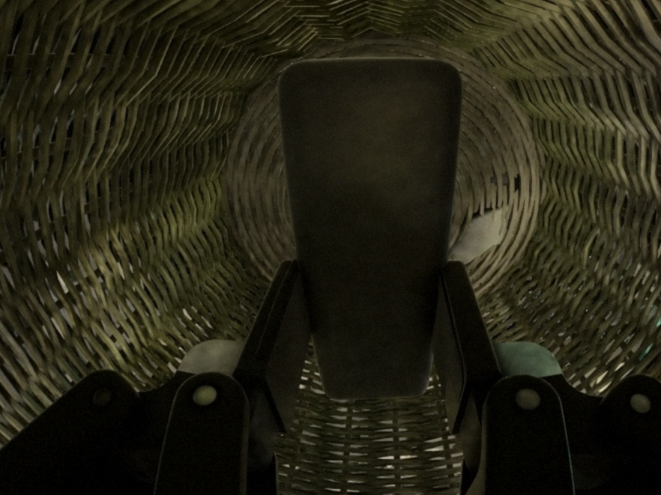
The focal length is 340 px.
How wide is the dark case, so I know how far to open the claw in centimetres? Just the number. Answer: 3.4
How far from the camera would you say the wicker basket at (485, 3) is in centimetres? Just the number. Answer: 8.8
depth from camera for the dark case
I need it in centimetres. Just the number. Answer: 6.1
